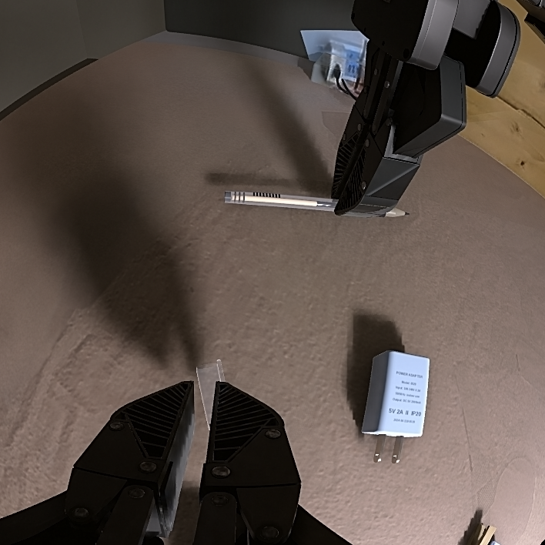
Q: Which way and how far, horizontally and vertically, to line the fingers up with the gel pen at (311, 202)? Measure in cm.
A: 6.2 to the right and 10.8 up
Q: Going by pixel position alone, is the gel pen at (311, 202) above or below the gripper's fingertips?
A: above
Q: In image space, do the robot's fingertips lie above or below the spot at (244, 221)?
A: below
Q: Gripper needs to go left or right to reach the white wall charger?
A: right
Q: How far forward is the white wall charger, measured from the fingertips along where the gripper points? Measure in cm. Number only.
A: 0.9
